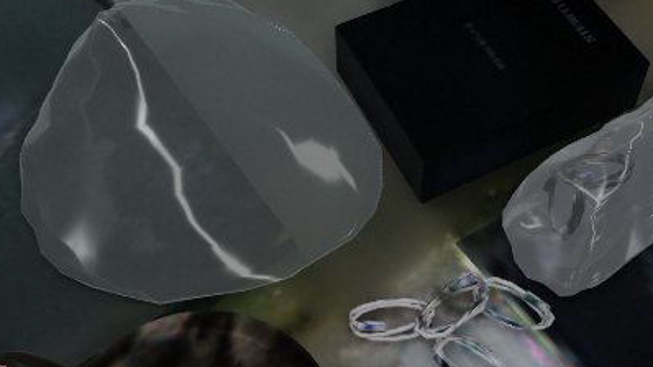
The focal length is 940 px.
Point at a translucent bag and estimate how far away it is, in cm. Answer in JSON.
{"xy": [210, 143], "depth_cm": 54.2}
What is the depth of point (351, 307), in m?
0.554
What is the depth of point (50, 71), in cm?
61.8
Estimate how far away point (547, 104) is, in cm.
59.0
